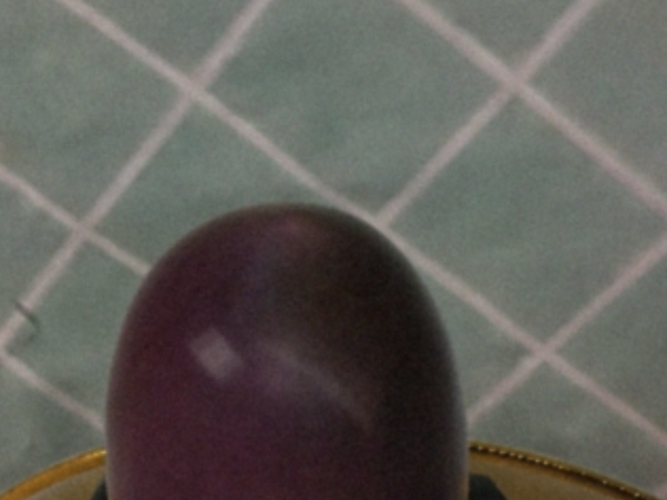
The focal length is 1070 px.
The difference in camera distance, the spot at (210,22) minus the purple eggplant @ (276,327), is 98 millimeters.
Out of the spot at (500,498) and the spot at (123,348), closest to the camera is the spot at (123,348).
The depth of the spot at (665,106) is 210 millimeters.
